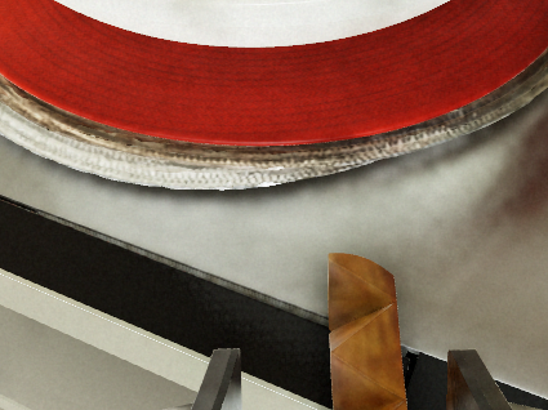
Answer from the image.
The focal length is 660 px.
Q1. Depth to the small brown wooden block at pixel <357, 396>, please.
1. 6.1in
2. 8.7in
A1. 2

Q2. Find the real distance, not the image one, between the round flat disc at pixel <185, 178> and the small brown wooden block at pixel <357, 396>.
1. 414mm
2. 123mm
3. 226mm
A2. 2

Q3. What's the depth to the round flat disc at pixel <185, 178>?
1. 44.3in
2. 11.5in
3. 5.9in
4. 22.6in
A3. 2

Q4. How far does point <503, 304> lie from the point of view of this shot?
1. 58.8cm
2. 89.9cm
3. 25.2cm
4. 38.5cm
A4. 3

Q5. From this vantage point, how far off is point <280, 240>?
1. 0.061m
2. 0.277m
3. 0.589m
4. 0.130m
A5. 2

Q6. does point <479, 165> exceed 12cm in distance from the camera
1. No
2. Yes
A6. 2

